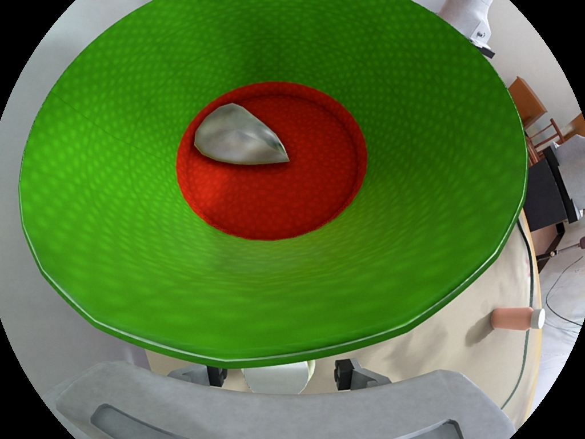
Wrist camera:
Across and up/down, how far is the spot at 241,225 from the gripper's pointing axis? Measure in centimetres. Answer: left by 4.6cm; up by 10.9cm
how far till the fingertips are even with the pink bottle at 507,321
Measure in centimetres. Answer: about 4.4cm
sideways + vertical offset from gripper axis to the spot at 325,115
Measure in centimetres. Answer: right by 5.6cm; up by 26.7cm
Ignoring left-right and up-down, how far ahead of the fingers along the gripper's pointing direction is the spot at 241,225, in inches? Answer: about 3.6in
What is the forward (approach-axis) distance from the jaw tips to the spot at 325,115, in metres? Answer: about 0.123m
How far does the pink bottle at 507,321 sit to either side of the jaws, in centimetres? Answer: right by 31.4cm
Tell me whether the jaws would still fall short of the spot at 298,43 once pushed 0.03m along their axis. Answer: yes
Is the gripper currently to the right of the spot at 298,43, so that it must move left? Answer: no
